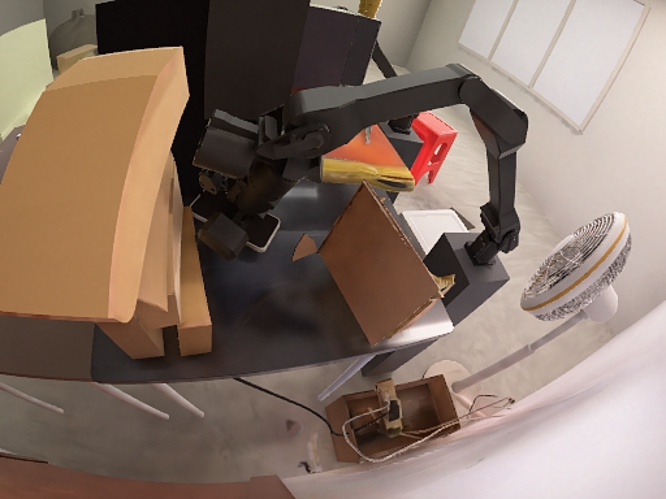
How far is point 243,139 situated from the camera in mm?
289

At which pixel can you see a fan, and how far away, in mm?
[586,281], 451 mm

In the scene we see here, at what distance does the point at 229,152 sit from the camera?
0.283 m

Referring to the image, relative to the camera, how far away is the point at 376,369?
3.324 ft

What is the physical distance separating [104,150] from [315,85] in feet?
1.274

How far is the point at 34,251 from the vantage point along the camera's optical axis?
103mm

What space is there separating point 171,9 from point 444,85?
1.155 ft

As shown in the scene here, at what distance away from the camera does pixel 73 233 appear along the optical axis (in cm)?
11.5

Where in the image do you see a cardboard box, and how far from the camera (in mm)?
(376, 270), 357 mm

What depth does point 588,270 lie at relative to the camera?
0.445 metres

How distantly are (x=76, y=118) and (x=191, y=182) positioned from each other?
0.361 metres

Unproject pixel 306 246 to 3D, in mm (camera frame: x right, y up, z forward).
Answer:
(-38, 5, 419)

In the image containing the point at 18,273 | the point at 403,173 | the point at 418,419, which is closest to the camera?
the point at 18,273

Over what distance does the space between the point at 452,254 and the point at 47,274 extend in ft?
2.144

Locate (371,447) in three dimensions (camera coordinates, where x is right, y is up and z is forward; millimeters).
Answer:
(119, -616, 769)

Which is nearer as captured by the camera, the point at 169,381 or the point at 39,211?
the point at 39,211

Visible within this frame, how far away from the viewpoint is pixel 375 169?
515mm

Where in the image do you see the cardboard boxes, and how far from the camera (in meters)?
(116,126), 0.140 meters

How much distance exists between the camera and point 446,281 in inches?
13.85

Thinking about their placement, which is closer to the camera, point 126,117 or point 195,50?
point 126,117
